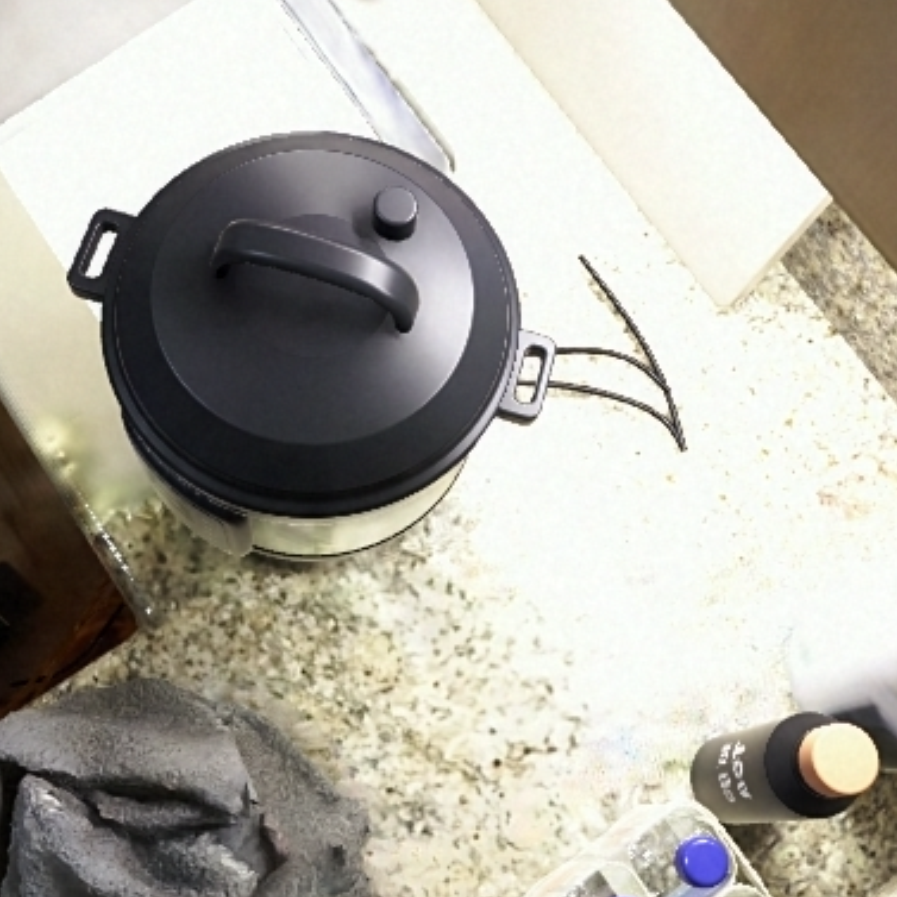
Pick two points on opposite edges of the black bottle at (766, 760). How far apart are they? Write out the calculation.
Actual span ≈ 6.4 cm
Endpoints: (757, 723), (782, 820)
Span in pixels = √((782 − 757)² + (820 − 723)²) = 100 px
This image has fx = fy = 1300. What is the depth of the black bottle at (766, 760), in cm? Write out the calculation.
Distance = focal length × actual span / span in pixels = 1300 × 6.4 / 100 = 83.2 cm
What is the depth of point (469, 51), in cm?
121.0
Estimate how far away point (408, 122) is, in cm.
122.5
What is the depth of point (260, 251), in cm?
79.0
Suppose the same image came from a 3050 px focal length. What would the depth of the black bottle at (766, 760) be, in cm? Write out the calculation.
Distance = focal length × actual span / span in pixels = 3050 × 6.4 / 100 = 195.2 cm
